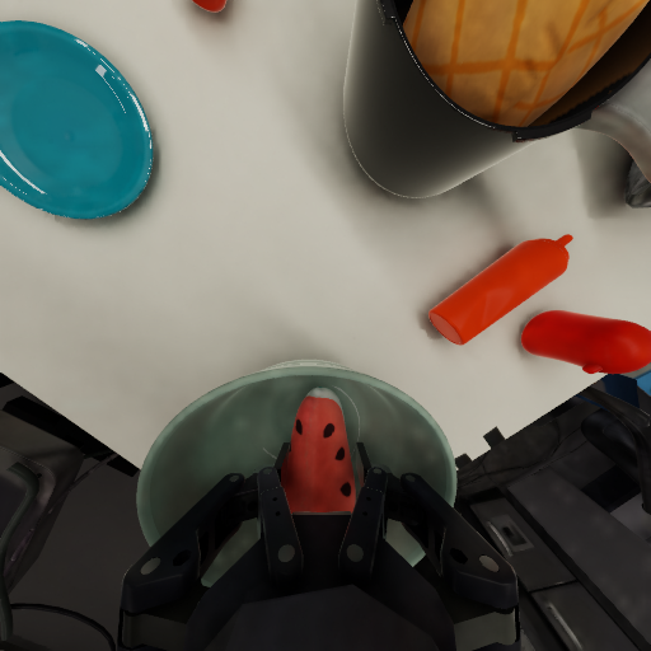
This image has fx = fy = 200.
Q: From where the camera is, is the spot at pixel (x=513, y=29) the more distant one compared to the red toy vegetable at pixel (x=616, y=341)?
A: No
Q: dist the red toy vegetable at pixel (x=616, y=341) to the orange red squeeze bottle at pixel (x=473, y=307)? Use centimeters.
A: 9.1
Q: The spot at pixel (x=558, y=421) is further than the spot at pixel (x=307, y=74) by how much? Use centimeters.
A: 109.5
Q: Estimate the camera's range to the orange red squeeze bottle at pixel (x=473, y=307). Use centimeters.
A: 14.4
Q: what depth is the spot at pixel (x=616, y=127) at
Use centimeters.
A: 8.5
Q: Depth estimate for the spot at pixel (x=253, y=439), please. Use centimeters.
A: 17.3
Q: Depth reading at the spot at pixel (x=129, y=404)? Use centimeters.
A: 17.9
